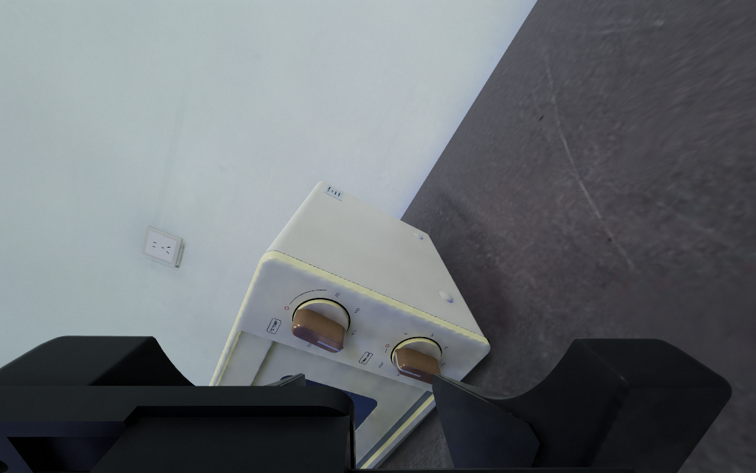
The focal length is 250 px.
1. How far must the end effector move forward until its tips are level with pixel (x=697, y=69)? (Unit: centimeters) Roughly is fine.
About 9 centimeters.
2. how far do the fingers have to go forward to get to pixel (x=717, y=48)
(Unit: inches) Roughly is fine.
About 3 inches.
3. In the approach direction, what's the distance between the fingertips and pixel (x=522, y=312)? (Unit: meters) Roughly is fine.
About 0.06 meters.
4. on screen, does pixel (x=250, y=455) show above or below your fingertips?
Below.
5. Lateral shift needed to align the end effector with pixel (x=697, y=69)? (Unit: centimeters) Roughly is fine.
Right by 22 centimeters.
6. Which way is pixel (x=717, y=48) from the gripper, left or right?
Right.
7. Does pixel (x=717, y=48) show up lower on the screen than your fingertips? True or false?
False.
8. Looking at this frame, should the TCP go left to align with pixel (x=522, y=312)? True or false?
False.
